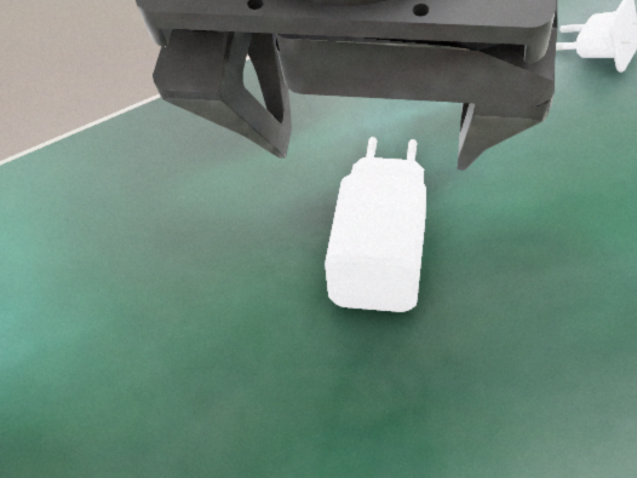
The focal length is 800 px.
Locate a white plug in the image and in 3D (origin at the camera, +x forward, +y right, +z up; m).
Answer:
(619,24), at (0.419, 0.159, 0.113)

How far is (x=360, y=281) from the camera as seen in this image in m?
0.33

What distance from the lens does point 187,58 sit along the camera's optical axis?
0.746 ft

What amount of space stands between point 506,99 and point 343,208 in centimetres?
13.7

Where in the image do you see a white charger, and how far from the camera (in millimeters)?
[384, 191], 338 millimeters

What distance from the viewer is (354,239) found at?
1.059 feet

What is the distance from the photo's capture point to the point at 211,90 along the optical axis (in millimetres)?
221

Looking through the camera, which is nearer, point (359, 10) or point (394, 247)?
point (359, 10)

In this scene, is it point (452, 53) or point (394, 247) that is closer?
point (452, 53)

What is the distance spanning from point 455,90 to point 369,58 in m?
0.02

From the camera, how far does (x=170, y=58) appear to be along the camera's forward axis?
228 millimetres

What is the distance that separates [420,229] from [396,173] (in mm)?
40

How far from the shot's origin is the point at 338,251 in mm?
320

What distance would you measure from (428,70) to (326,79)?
26 mm

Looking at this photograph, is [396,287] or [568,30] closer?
[396,287]

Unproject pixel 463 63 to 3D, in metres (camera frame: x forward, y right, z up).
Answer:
(0.200, 0.036, 0.044)

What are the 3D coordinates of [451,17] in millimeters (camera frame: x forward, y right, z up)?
(186, 31, 52)

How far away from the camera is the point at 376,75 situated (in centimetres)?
20.7

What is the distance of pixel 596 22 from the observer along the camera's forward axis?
43.7cm
